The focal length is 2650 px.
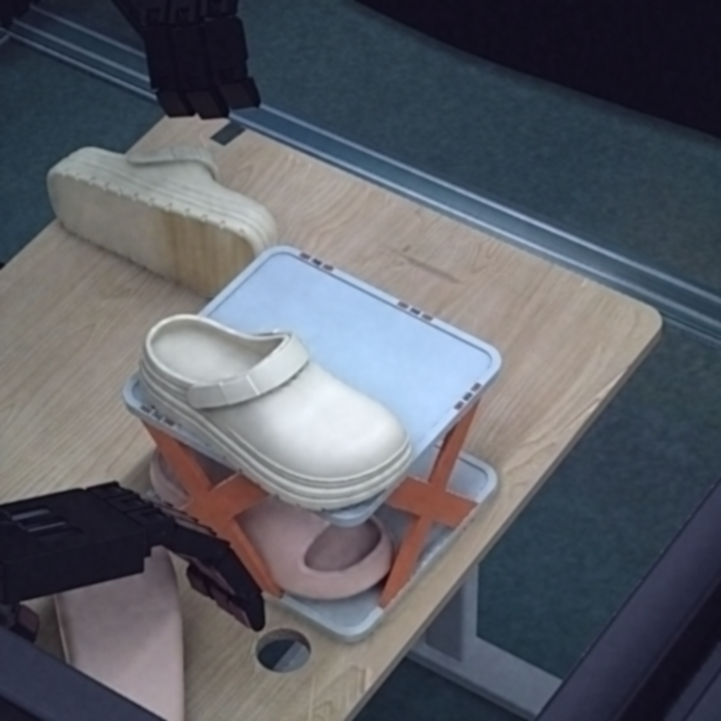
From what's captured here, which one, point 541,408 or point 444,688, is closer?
point 541,408

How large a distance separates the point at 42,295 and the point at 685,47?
1.296 metres

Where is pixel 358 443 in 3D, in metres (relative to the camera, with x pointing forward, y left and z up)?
(2.201, 0.002, -0.069)

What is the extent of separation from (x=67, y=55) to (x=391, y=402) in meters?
1.695

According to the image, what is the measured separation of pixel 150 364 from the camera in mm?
2288

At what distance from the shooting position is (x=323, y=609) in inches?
93.01

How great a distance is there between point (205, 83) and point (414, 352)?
0.310 meters

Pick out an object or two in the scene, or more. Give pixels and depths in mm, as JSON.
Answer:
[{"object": "cream clog", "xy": [207, 373], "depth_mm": 2304}]

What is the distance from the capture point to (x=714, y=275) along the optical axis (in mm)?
3572

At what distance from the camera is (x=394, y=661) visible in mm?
2345

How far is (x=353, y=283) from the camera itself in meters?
2.416

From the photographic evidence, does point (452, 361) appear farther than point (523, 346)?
No

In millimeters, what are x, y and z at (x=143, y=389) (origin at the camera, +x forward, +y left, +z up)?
(2314, 190, -25)

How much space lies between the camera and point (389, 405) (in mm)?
2315

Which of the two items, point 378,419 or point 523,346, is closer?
point 378,419

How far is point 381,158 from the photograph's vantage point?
3709mm

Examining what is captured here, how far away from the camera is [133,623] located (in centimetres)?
227.3

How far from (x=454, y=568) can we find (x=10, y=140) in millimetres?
1573
